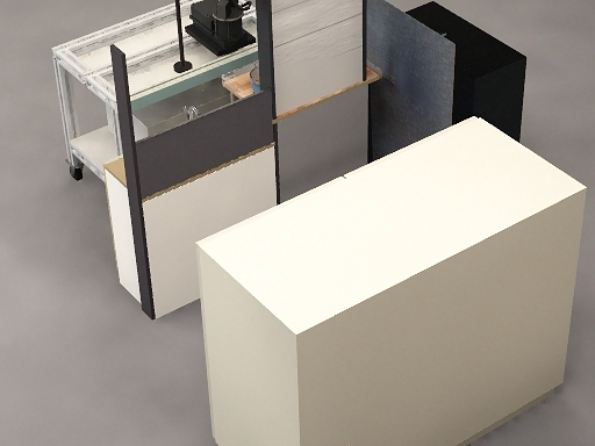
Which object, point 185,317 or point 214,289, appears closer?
point 214,289

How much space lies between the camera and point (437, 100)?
412.5cm

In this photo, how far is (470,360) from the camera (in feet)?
11.728

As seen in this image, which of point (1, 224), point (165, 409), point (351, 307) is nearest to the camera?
point (351, 307)

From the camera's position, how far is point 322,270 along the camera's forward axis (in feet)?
10.763

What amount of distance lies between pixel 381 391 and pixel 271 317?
1.292 ft

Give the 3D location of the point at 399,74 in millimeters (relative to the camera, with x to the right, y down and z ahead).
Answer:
(298, -435, 4238)

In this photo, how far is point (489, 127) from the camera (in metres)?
3.718

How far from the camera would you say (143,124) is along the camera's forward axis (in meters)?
4.437

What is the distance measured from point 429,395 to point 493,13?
240.5 centimetres

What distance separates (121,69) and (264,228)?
24.31 inches

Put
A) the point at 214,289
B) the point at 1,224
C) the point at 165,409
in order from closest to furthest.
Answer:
the point at 214,289 → the point at 165,409 → the point at 1,224

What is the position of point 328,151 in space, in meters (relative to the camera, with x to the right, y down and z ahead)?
(0.092, -0.213, 4.300)

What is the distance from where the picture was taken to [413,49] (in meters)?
4.128

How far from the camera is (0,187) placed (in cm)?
474.5

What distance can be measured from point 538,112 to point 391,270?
1915 millimetres

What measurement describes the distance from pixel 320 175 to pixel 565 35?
1542 mm

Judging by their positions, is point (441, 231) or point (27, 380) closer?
point (441, 231)

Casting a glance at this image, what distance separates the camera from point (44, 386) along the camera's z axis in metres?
4.002

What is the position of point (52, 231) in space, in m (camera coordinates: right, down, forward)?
(-0.771, 0.027, 4.551)

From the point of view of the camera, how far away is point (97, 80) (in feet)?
14.222

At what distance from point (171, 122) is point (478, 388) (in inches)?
54.40
